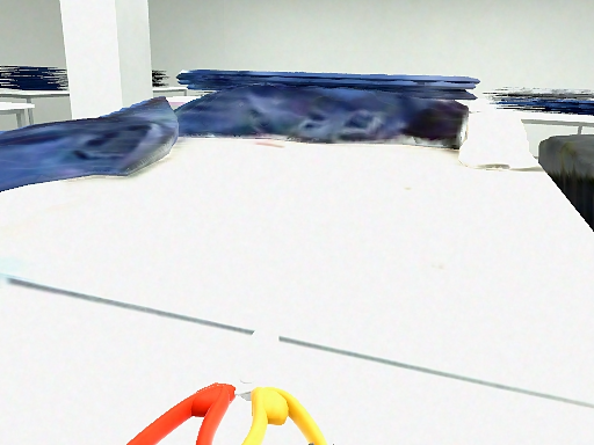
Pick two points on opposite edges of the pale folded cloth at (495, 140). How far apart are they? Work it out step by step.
Real size: about 15.3 cm
Opposite edges: (466, 139), (528, 143)
Size in pixels = sqrt((528 - 466)^2 + (143 - 139)^2) = 62 px
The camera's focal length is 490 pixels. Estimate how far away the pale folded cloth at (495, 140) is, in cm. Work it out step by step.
Depth = focal length * real size / size in pixels = 490 * 15.3 / 62 = 120.9 cm
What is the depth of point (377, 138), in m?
1.340
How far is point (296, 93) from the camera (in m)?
1.494
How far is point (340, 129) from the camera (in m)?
1.343
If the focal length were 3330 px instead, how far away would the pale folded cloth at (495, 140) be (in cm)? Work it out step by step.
Depth = focal length * real size / size in pixels = 3330 * 15.3 / 62 = 821.8 cm
